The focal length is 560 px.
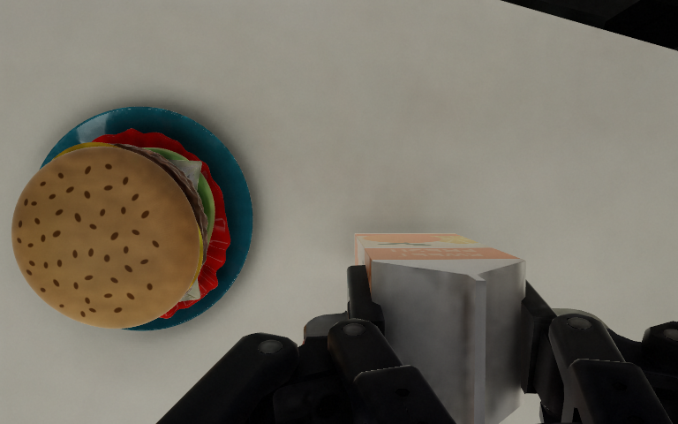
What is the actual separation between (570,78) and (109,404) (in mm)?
258

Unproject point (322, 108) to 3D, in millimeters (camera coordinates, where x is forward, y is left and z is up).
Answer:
(251, 7, 47)

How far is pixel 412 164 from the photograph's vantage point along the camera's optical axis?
252 millimetres

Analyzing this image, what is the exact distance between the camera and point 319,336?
0.130 m

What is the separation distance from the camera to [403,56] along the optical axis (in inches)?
9.83

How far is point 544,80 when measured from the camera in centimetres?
25.0

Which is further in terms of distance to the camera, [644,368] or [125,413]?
[125,413]

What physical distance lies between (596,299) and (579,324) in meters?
0.147

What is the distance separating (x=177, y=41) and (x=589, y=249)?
209 millimetres

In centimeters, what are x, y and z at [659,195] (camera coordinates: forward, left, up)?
(25.2, -14.5, 0.7)

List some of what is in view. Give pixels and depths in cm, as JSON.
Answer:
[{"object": "toy burger", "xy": [94, 215], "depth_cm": 18.5}]

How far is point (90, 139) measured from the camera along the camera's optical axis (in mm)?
245

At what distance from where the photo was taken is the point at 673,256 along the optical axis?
25.3 centimetres

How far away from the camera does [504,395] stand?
0.437ft

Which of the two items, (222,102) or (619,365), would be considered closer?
(619,365)

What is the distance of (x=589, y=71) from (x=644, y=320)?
11.6 centimetres

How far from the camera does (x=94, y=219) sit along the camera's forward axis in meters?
0.185

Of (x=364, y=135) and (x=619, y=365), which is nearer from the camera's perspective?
(x=619, y=365)
